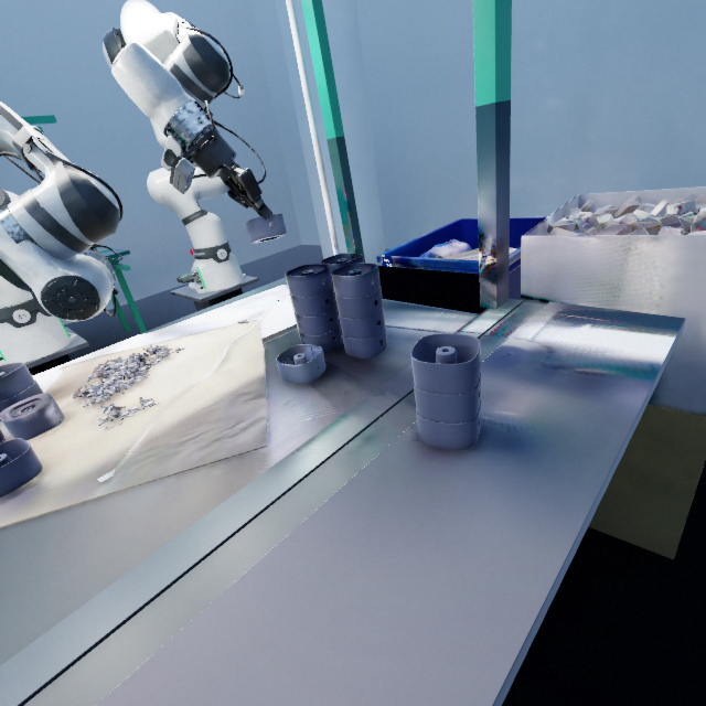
sensor-to-white rod located at <332, 226> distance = 46 in.
depth to the grey-purple housing located at <44, 416> = 28 in.
point <640, 199> z distance from camera = 46 in.
camera depth of the blue-grey plastic housing located at <254, 231> = 33 in.
front-most of point <77, 426>, point <178, 530> = Point <178, 530>.
range to point <188, 57> = 29 in.
